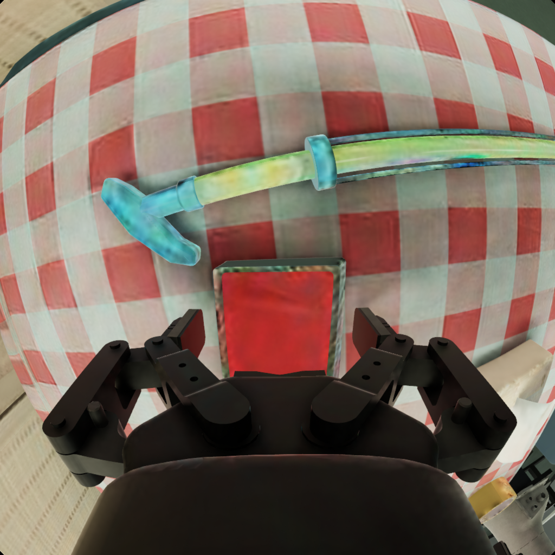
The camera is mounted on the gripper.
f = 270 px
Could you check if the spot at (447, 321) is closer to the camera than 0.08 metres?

no

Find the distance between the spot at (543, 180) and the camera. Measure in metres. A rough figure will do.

0.15 metres

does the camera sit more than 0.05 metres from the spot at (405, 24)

yes

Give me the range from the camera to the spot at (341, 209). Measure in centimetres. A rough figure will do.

16 centimetres

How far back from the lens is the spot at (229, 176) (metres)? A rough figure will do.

0.13 metres

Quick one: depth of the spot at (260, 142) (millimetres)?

147 millimetres

